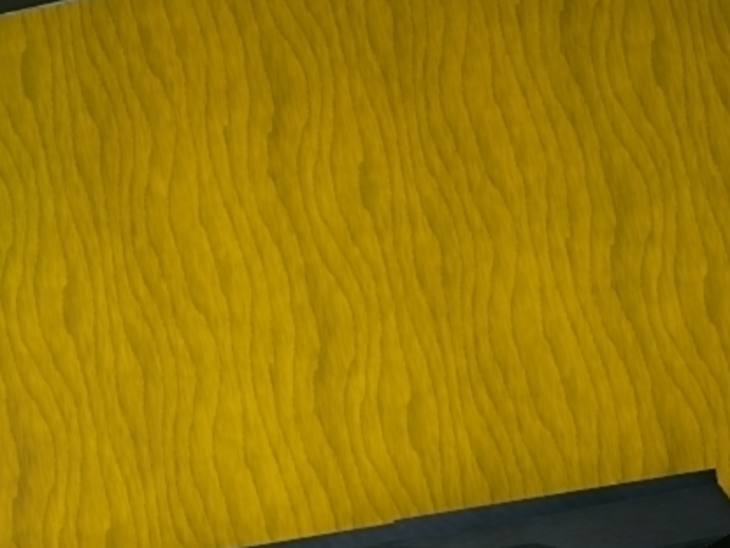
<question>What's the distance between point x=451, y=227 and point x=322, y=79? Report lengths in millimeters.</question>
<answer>52 mm</answer>
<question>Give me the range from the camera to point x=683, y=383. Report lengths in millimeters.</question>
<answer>1028 mm</answer>
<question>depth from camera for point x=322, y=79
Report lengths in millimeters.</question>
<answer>1052 mm</answer>
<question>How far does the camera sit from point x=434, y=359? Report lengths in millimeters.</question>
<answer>1030 mm</answer>
